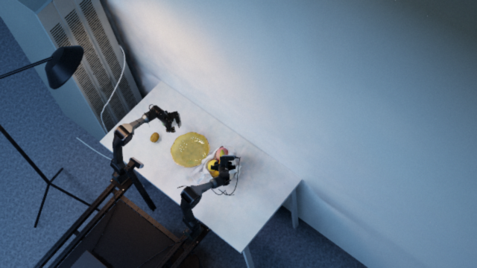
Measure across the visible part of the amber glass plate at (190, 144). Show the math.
True size ≈ 24.1 cm
Edge pixels: (172, 157), (207, 142)
Apparent size = √((207 − 172)² + (157 − 142)²) = 38 px
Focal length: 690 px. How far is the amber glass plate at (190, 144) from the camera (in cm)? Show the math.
Distance from the camera = focal length × true size ÷ apparent size = 690 × 24.1 ÷ 38 = 437.6 cm
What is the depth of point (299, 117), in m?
3.467
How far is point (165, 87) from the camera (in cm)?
456.1
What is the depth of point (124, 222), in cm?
415.9
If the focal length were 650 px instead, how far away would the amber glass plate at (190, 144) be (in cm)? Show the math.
Distance from the camera = focal length × true size ÷ apparent size = 650 × 24.1 ÷ 38 = 412.2 cm
